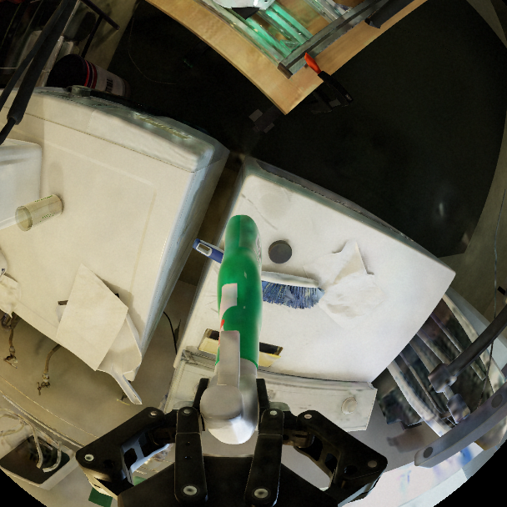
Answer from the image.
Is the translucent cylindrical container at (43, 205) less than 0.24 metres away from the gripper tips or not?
no

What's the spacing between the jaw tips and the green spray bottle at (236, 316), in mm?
roughly 65 millimetres

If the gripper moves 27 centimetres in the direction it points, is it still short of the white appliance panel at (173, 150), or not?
no

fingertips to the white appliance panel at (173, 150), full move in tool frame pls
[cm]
left 10.2 centimetres, then up 25.4 centimetres, then forward 19.9 centimetres

